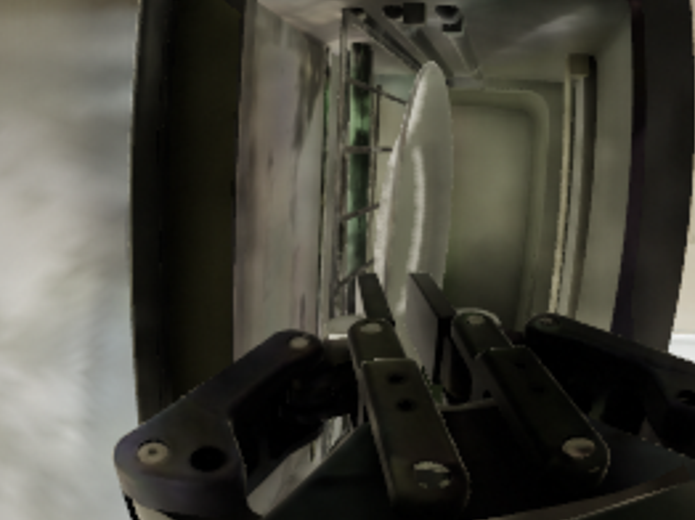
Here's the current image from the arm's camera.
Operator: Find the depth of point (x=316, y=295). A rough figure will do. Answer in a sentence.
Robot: The camera is 0.28 meters from point (x=316, y=295).
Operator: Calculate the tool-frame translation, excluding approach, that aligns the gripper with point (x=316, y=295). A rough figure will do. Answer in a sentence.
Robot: It's 0.02 meters left and 0.04 meters down in the gripper's frame.
